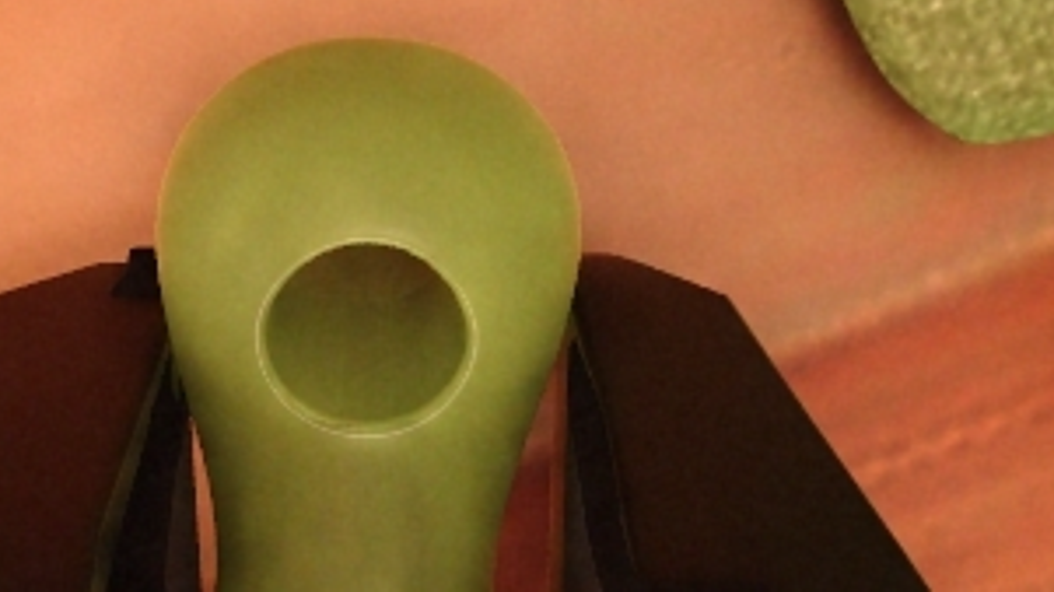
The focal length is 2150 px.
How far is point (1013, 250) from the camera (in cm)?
14.4
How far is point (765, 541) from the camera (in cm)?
9.2
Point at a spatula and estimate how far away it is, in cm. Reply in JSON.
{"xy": [358, 422], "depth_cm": 10.6}
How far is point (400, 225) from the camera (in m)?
0.102
